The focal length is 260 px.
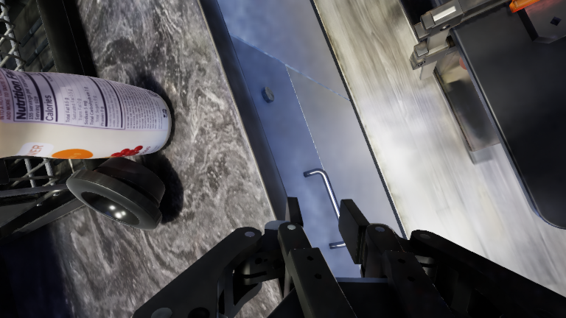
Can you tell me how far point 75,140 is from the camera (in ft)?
0.67

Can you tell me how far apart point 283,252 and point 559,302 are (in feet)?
0.29

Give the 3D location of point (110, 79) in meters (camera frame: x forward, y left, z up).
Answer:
(0.329, 0.217, 0.100)

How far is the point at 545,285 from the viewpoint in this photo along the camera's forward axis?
2.703ft

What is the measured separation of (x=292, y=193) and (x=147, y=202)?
155 millimetres

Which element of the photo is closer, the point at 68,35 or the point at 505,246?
the point at 68,35

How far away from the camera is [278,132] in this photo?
0.34m

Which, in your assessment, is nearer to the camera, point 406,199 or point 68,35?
point 68,35

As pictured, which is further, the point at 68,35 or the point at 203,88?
the point at 68,35

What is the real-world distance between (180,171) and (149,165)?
49mm

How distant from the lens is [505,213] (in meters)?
0.85

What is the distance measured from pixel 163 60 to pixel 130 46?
0.06 m

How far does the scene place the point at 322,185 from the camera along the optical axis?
40.2 centimetres

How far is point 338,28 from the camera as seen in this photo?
1043 mm

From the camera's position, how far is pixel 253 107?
0.28m

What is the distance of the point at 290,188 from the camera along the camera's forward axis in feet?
1.02

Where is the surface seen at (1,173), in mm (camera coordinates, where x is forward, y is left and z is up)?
(238, 256, -13)
